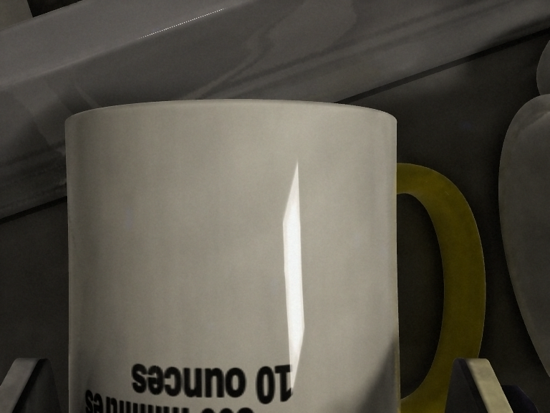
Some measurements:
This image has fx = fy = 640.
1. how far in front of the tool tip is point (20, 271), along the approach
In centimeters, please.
5.4 cm
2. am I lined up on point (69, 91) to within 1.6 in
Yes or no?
No
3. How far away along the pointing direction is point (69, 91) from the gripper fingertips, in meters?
0.023 m
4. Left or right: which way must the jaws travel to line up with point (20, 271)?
Left
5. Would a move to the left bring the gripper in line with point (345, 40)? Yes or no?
No
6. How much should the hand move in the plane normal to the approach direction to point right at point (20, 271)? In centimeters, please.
7.6 cm to the left, 1.2 cm down
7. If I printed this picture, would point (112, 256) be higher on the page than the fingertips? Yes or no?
Yes
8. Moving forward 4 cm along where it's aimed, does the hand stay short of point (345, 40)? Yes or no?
Yes
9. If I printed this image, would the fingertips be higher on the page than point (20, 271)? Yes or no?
No
